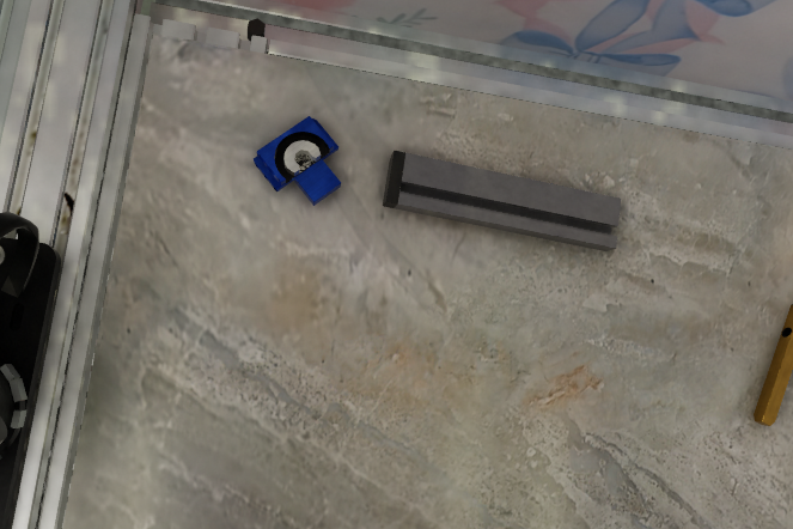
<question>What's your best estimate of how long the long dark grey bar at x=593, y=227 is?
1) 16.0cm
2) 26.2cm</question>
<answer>1</answer>
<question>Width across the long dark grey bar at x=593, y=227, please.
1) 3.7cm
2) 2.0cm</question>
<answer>1</answer>
